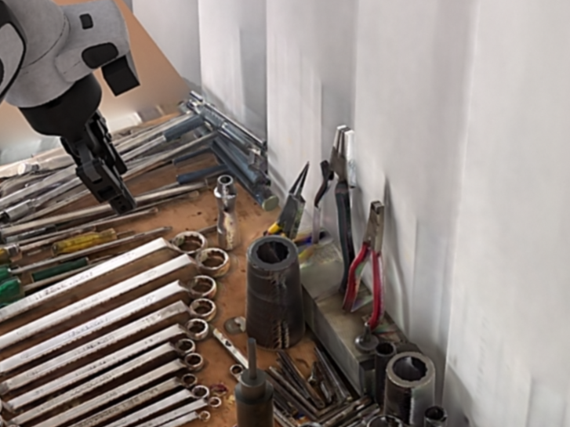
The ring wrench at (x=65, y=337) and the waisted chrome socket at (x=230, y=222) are 22 cm apart.
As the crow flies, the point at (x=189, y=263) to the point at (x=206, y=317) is 7 cm.
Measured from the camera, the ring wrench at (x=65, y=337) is 171 cm away.
